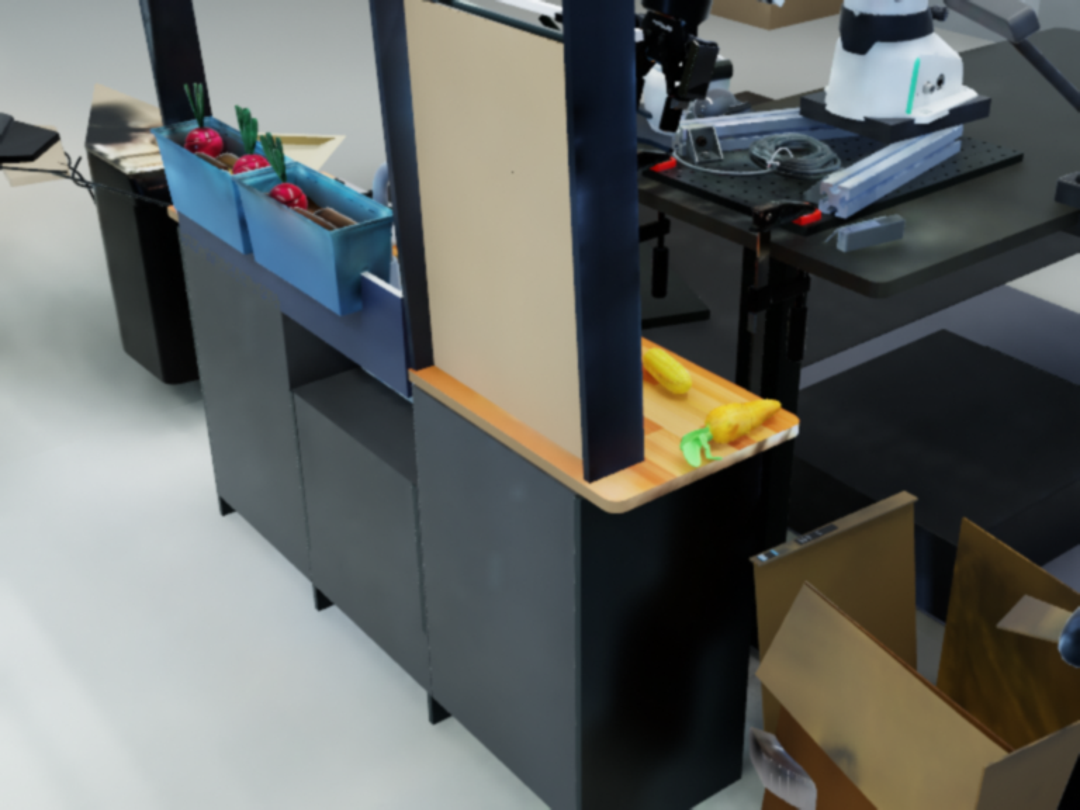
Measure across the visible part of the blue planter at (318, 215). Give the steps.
Real size ≈ 14.6 cm
Edge pixels: (284, 278), (337, 181)
Size in pixels = √((337 − 284)² + (278 − 181)²) = 111 px
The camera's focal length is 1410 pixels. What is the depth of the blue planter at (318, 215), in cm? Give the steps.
Distance = focal length × real size / size in pixels = 1410 × 14.6 / 111 = 185.5 cm
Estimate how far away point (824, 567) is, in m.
1.775
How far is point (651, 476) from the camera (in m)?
1.511
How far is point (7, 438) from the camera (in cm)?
273.2
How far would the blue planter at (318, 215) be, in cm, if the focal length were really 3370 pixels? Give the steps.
Distance = focal length × real size / size in pixels = 3370 × 14.6 / 111 = 443.3 cm
